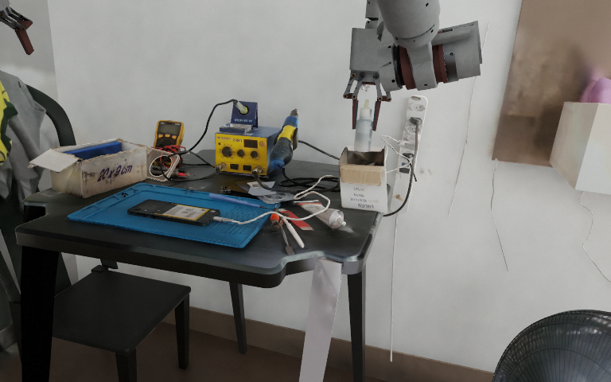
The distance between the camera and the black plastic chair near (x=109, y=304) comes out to 1.333 m.
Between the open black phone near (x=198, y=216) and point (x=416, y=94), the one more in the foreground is the open black phone near (x=198, y=216).
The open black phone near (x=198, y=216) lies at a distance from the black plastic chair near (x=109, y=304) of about 0.672 m.
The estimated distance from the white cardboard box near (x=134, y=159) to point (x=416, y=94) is 0.768 m.
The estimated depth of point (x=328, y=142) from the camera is 1.367 m.
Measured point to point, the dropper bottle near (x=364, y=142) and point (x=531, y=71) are 0.522 m apart.
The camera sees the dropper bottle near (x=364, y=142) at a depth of 0.945 m.
